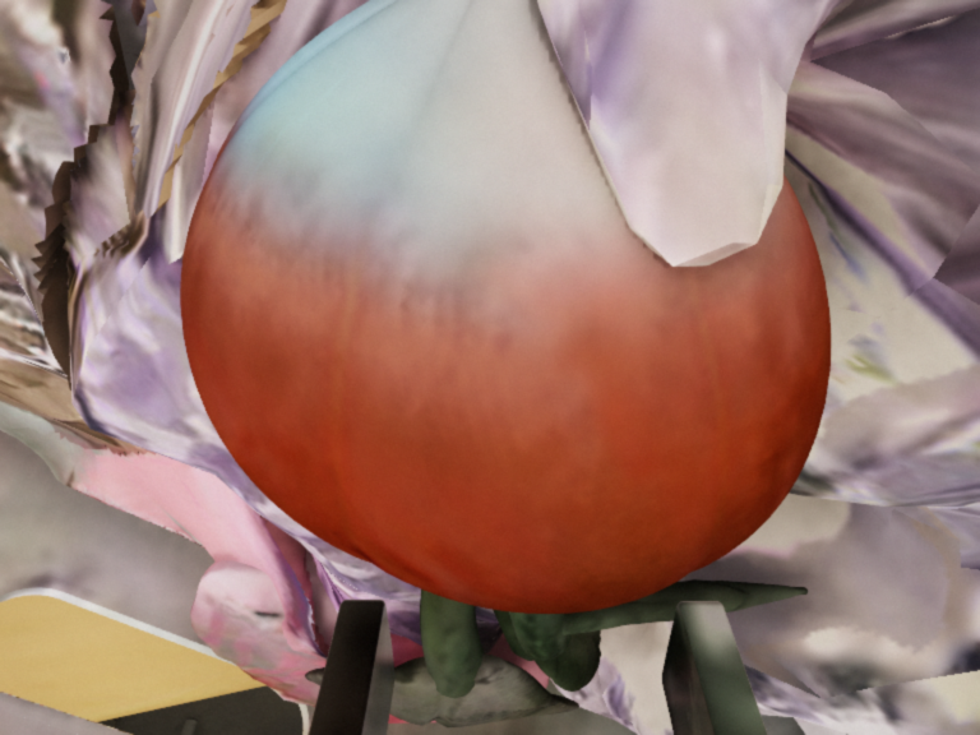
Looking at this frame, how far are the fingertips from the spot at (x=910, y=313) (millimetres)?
79 mm
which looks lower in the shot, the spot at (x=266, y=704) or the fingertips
The spot at (x=266, y=704)
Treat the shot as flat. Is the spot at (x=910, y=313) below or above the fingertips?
Above
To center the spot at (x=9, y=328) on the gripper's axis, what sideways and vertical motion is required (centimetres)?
10.9 cm left, 3.1 cm up
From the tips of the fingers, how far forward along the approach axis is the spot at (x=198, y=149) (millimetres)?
20 mm
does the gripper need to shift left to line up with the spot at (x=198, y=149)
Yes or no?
Yes
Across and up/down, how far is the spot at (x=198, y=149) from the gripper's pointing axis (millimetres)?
47 mm left, 76 mm up
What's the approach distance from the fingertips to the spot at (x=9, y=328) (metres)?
0.051 m
